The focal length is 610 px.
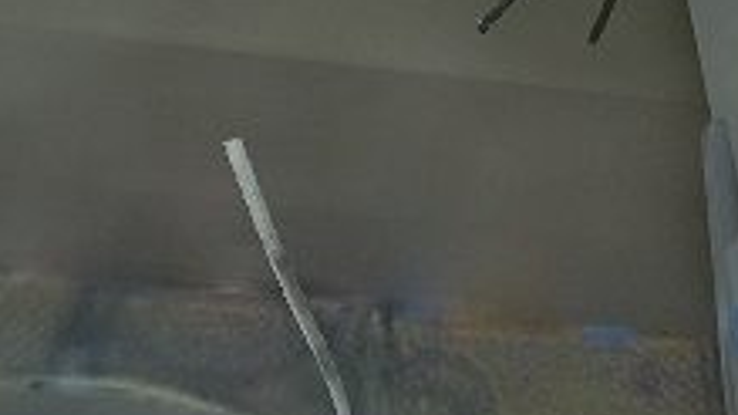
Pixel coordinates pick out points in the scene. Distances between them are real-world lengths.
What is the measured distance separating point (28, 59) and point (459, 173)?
23.51 inches

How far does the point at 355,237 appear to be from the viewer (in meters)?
0.747

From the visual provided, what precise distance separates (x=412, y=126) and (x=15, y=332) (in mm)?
530

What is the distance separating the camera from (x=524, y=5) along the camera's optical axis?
101.8 cm

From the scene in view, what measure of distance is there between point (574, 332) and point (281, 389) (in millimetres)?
336

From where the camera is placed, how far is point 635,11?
1.020 meters

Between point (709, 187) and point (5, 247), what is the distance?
86.0 cm

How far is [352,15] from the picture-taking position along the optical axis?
38.82 inches

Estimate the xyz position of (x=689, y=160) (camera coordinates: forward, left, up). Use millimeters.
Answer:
(836, -450, 61)

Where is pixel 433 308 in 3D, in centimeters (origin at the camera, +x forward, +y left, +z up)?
(69.1, -7.8, -12.0)

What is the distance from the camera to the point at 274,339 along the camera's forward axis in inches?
26.22

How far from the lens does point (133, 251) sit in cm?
72.9

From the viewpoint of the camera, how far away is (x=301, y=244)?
740mm

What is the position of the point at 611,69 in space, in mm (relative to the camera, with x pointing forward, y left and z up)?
(938, -372, 201)

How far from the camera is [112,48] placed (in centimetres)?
92.4

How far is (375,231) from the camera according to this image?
0.754m

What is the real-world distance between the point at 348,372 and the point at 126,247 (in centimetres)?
29.8
